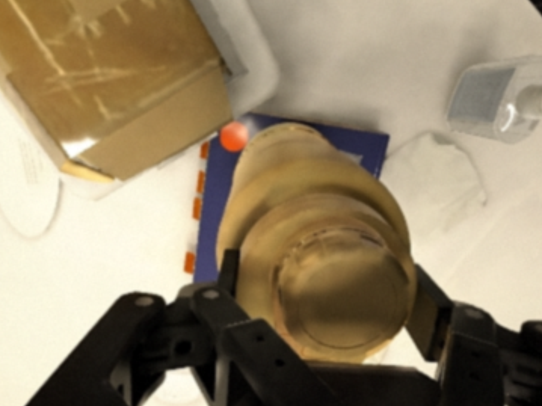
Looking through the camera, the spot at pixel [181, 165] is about 44.7cm away.
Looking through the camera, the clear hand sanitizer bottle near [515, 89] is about 34.0cm away.
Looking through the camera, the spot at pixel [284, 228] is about 13.5cm away.
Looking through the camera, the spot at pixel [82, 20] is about 24.2cm away.
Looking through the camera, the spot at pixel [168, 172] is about 44.9cm away.
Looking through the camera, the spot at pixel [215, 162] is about 40.0cm away.
